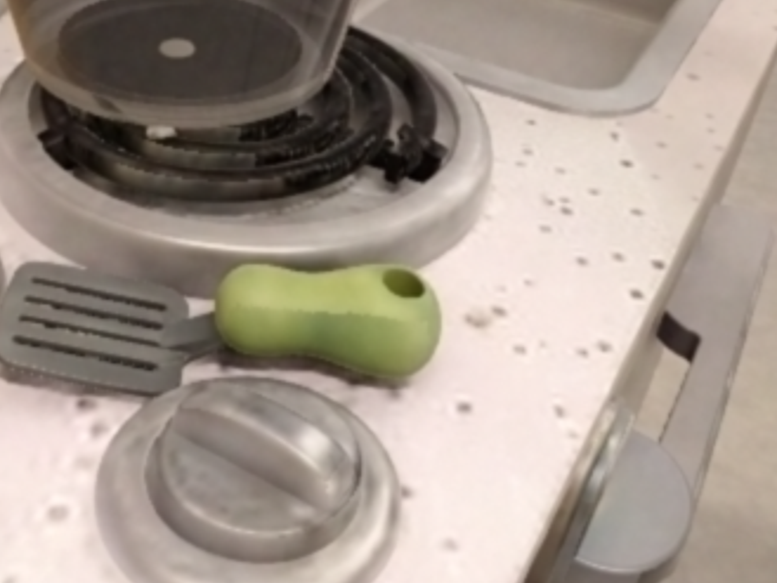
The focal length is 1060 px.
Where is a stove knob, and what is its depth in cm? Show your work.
Location: (249, 496)
Opposite edges: (154, 473), (363, 473)
Size in pixels = 363 - 154 = 209 px
Physical size ≈ 3.6 cm
Depth = focal length × physical size / size in pixels = 1060 × 3.6 / 209 = 18.3 cm
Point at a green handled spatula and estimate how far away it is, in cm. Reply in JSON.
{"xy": [334, 310], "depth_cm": 20.6}
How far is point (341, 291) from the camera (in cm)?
20.7
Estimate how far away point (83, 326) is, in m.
0.216
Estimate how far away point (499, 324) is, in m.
0.233
